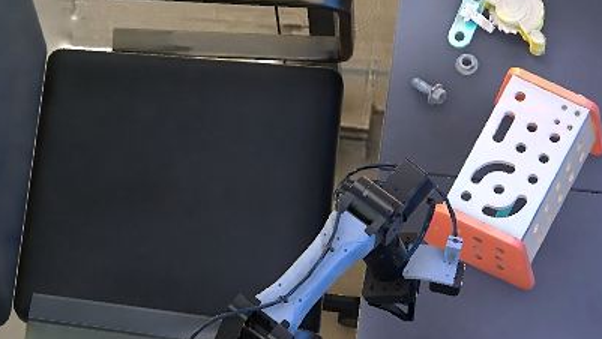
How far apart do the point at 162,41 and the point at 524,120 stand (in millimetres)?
704

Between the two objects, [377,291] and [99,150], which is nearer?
[377,291]

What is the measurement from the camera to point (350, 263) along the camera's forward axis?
381.2cm

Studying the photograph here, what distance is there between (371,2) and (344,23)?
0.735 meters

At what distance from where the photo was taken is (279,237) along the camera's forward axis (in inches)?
174.01

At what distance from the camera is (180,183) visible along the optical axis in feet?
14.627

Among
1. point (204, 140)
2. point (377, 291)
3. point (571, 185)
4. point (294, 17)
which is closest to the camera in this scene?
point (377, 291)

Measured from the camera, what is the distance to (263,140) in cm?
447.9

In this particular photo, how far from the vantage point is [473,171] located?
13.547ft

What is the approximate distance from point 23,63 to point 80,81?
185 mm

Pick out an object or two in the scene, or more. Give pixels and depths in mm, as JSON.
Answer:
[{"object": "teal strip", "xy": [469, 27], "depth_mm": 4371}, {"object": "toolbox", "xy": [520, 240], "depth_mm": 4086}]

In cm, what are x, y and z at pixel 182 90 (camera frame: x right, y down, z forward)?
(-18.1, -12.0, 451.4)

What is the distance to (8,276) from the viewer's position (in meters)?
4.366

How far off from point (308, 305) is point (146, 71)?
33.85 inches

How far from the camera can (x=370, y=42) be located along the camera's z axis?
5137 millimetres

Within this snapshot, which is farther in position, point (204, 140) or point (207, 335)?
point (204, 140)

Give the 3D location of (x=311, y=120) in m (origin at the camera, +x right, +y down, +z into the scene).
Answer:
(0.016, -0.074, 4.487)

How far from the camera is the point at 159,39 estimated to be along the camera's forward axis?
181.13 inches
